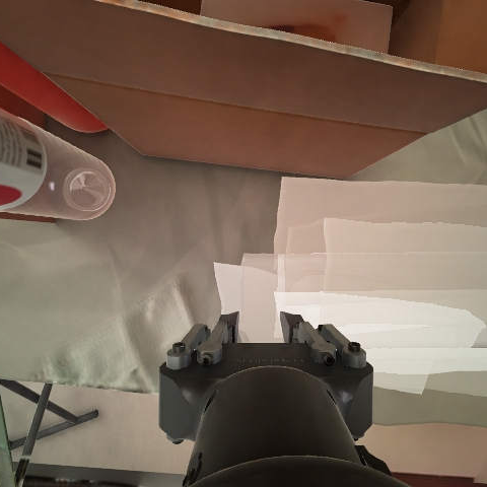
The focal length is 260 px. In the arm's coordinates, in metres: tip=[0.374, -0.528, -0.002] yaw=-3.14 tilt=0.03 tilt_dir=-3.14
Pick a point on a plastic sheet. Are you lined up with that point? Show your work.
Plastic sheet: pixel (408, 264)
Where the gripper would land: (257, 304)
Error right in the image ≈ 0.150 m
Error up in the image ≈ 0.043 m
Image right, in the arm's axes = (cos(yaw), sin(yaw)) = (cos(-3.14), sin(-3.14)) = (-1.000, -0.002)
Image up, in the arm's axes = (-sin(yaw), cos(yaw)) = (0.002, -1.000)
Move = error right * image right + error up * image up = 0.150 * (-1.000, -0.002) + 0.043 * (0.002, -1.000) = (-0.150, -0.043) m
New position = tip + move = (0.374, -0.528) + (-0.150, -0.043) = (0.224, -0.571) m
Length of the move = sqrt((-0.150)^2 + (-0.043)^2) = 0.156 m
Lined up (within 0.02 m)? 0.156 >= 0.02, so no
